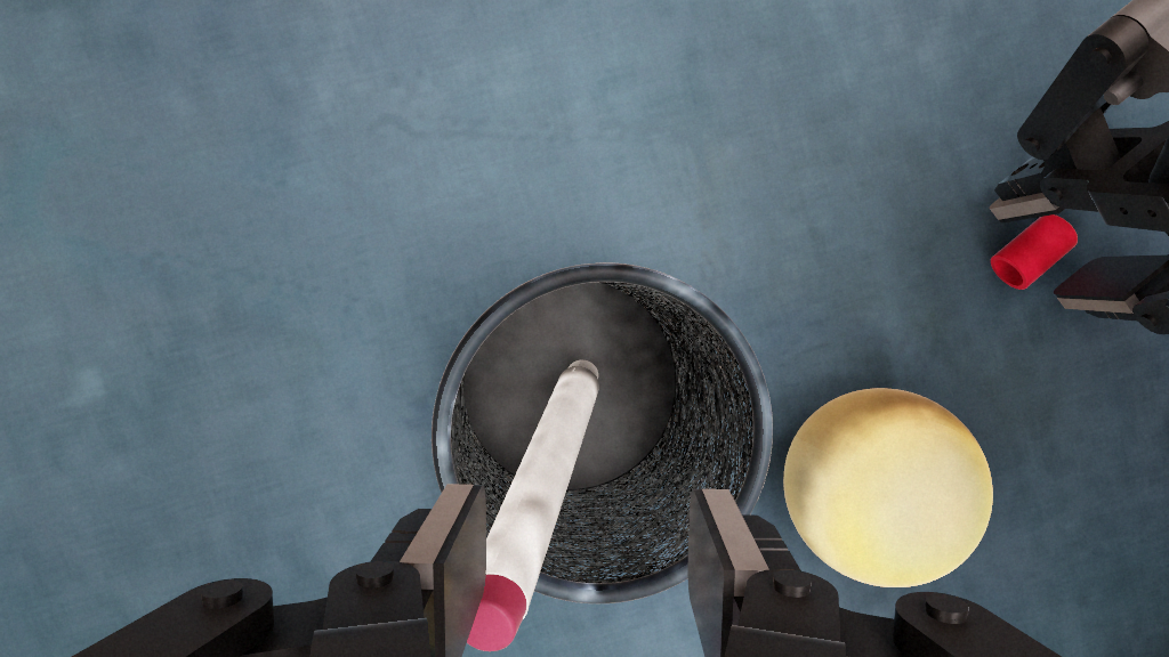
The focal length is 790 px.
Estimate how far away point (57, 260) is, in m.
0.266
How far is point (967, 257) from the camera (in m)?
0.300
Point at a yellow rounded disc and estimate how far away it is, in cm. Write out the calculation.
Location: (884, 518)
Edge pixels: (818, 557), (957, 418)
Span in pixels = sqrt((957 - 818)^2 + (557 - 418)^2) = 197 px
Actual span: about 6.3 cm
Distance = focal length * actual span / span in pixels = 790 * 6.3 / 197 = 25.3 cm
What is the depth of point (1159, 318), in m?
0.243
